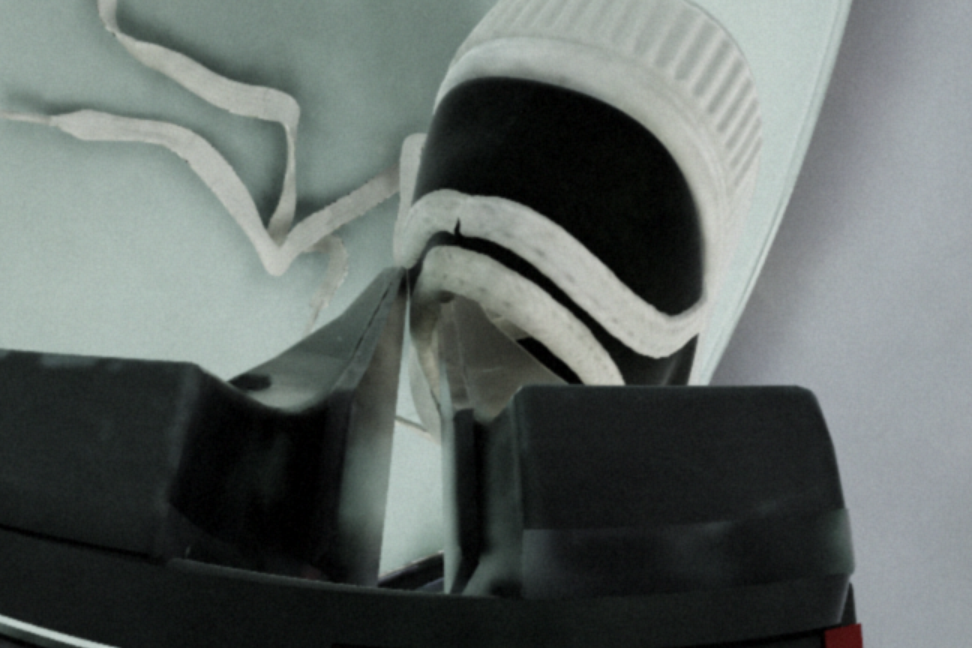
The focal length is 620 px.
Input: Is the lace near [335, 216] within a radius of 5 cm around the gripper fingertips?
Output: no
